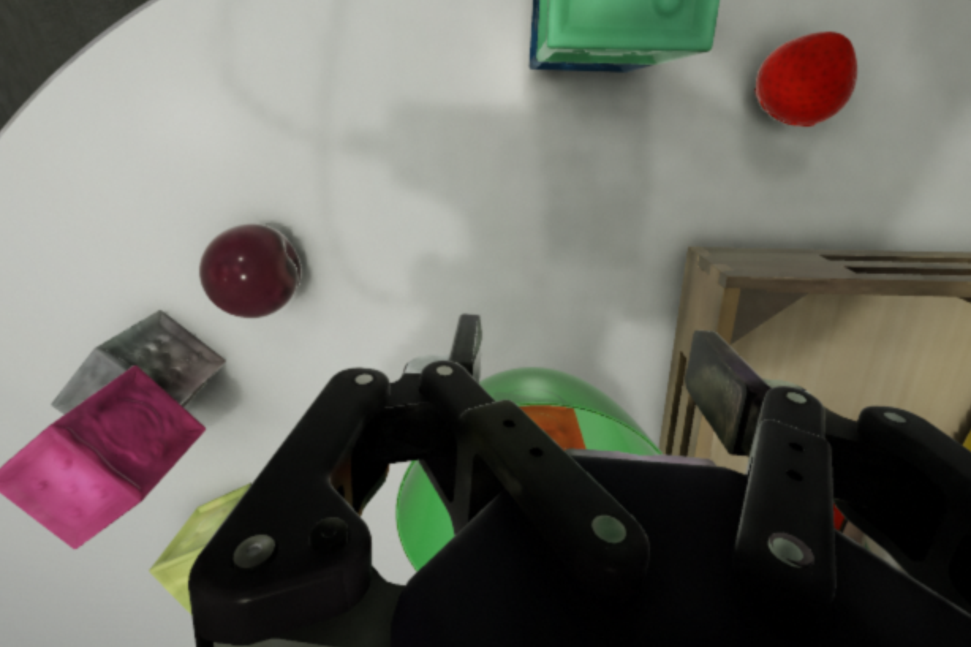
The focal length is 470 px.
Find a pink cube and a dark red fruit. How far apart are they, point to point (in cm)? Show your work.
Pink cube: pixel (70, 476), depth ≈ 22.4 cm
Dark red fruit: pixel (261, 264), depth ≈ 25.2 cm
Gap in the image plane ≈ 12.8 cm
Depth gap = 25.2 - 22.4 = 2.8 cm
Distance = √(gap in the image plane² + depth gap²) = √(12.8² + 2.8²) = 13.1 cm
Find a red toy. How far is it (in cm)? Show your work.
Pixel: (796, 89)
Opposite edges: (805, 35), (805, 126)
Size in pixels = 126 - 35 = 91 px
Physical size ≈ 4.1 cm
Depth = focal length × physical size / size in pixels = 470 × 4.1 / 91 = 21.2 cm
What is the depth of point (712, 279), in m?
0.249
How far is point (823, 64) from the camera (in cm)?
21.0
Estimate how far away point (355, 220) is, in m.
0.287
